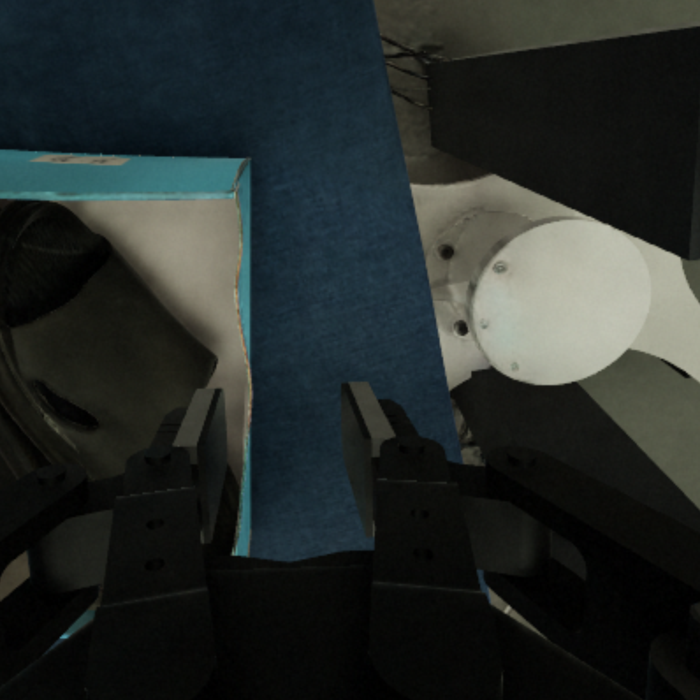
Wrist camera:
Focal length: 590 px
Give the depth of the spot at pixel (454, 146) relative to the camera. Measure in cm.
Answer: 89.8 centimeters
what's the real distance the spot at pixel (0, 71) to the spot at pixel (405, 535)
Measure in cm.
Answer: 36.2 centimeters
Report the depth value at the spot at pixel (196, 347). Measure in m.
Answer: 0.349 meters
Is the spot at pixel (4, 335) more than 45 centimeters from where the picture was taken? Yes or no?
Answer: No
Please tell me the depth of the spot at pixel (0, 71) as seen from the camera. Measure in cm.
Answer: 30.6 centimeters
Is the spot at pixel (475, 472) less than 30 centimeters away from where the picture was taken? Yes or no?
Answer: Yes
